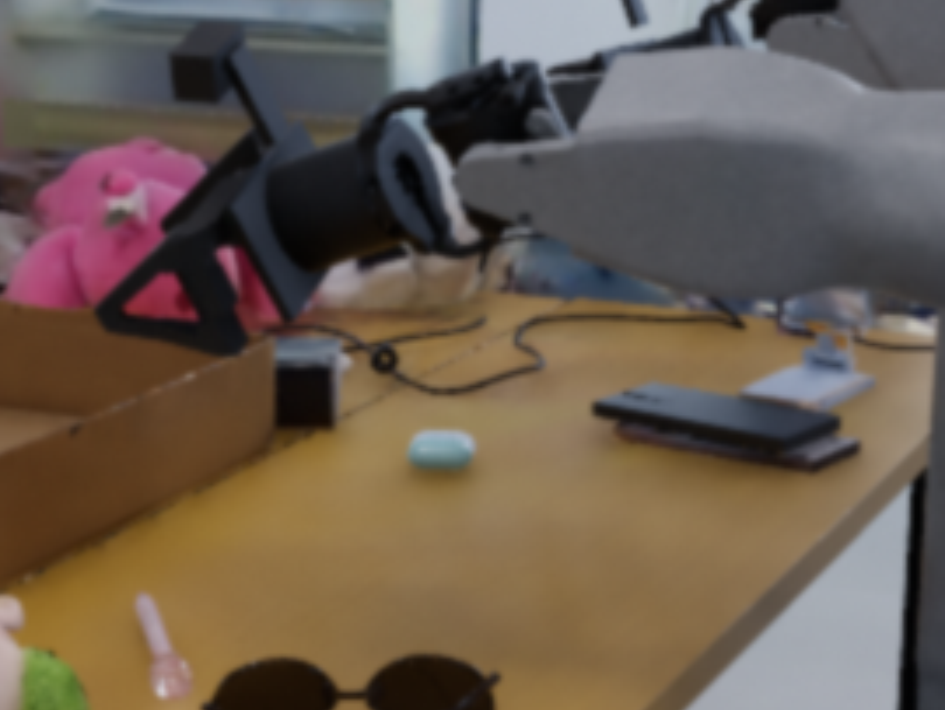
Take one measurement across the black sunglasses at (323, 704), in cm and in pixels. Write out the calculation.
True size ≈ 14.7 cm
Edge pixels: (200, 707), (493, 700)
Size in the image = √((493 - 200)² + (707 - 700)²) = 293 px
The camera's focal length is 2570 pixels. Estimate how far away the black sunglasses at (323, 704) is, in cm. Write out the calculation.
Depth = focal length × true size / size in the image = 2570 × 14.7 / 293 = 128.9 cm
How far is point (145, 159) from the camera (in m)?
2.245
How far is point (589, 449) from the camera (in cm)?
180.0
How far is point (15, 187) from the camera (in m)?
2.402
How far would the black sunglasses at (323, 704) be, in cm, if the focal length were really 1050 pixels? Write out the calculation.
Depth = focal length × true size / size in the image = 1050 × 14.7 / 293 = 52.7 cm
